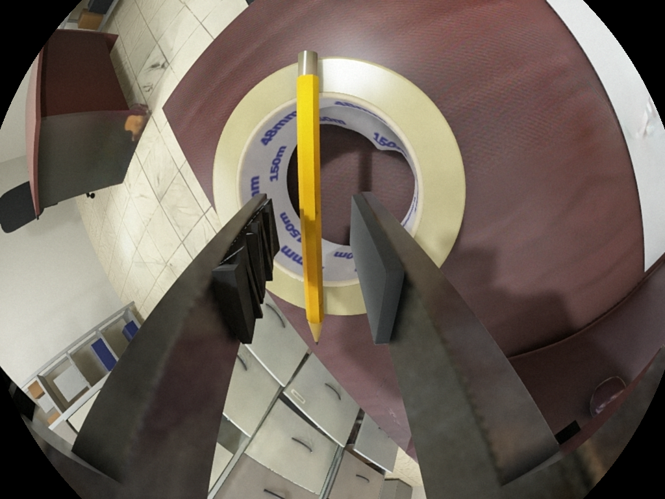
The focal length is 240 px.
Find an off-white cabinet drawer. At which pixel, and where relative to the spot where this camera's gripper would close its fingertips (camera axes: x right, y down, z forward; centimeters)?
(280,451), offset (-20.2, 82.7, 65.0)

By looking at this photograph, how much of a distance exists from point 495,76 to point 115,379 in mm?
170

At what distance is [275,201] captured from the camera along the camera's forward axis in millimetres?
132

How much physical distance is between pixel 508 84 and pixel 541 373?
17.2 cm

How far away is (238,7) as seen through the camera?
0.679m

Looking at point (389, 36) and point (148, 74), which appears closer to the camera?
point (389, 36)

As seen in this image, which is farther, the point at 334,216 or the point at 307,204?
the point at 334,216

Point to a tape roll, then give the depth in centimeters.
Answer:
[395,115], 7.3 centimeters

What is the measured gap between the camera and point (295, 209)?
5.90 inches

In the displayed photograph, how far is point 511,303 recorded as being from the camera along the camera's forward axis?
0.419 feet

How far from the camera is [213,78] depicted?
131mm

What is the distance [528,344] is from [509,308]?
4.4 centimetres

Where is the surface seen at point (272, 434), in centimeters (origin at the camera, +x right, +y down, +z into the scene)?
(-24.0, 73.9, 75.9)

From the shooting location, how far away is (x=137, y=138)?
3.565 ft

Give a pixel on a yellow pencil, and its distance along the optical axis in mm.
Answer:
(310, 282), 98 mm

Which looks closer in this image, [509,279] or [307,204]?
[307,204]

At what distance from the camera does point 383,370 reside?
0.583 feet

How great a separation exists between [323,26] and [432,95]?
0.077 metres

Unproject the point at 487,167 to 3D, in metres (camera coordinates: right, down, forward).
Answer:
(0.083, -0.044, 0.107)

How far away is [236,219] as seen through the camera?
0.058 meters
